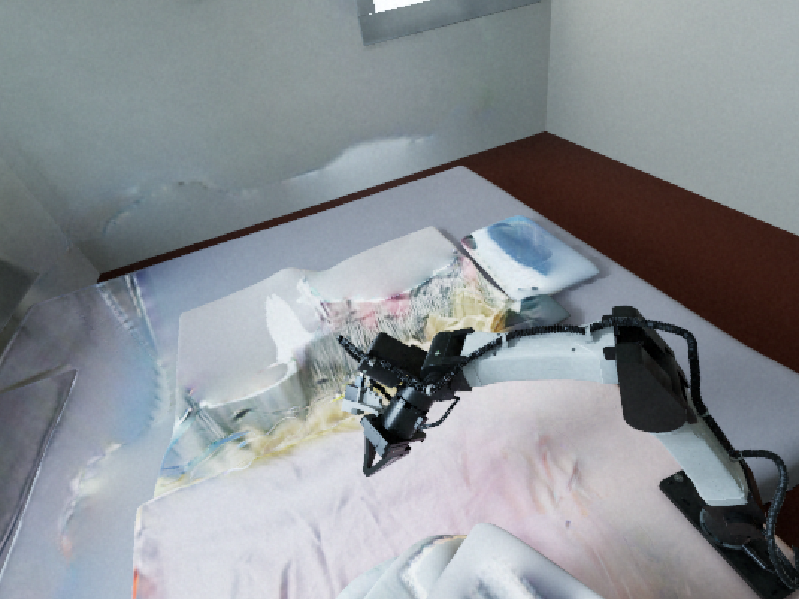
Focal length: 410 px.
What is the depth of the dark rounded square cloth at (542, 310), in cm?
112.2
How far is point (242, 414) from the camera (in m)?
1.017
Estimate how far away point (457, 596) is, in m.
0.521
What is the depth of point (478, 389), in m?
0.946
